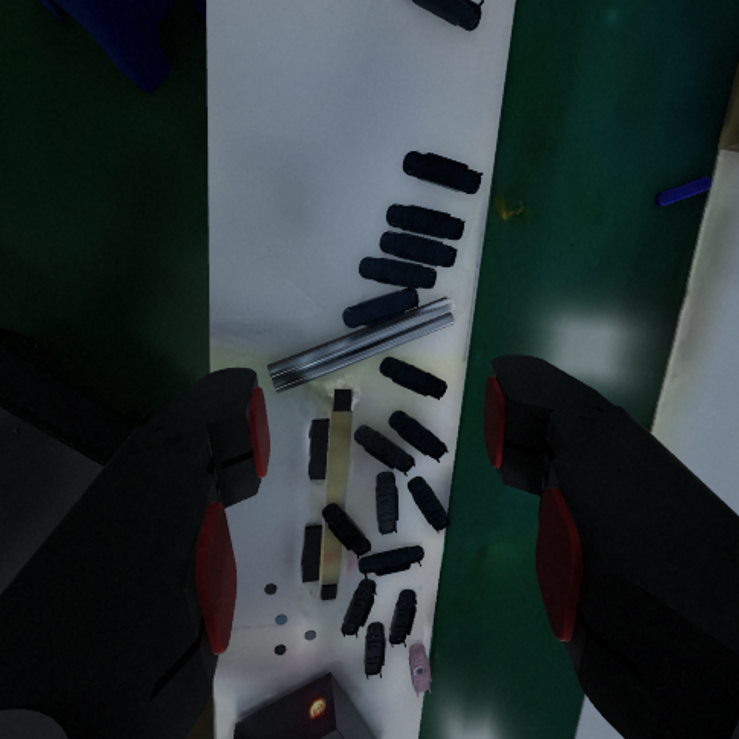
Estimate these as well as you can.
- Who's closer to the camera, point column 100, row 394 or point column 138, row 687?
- point column 138, row 687
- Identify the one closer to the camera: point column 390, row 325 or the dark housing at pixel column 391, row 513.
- point column 390, row 325
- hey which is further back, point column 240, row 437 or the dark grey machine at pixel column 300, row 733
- the dark grey machine at pixel column 300, row 733
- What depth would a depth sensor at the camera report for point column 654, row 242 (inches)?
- roughly 21.2 inches
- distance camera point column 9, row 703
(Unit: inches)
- roughly 2.7 inches
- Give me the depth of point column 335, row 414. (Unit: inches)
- roughly 20.4 inches
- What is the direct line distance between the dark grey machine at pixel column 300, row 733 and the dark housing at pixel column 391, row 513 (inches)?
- roughly 11.7 inches
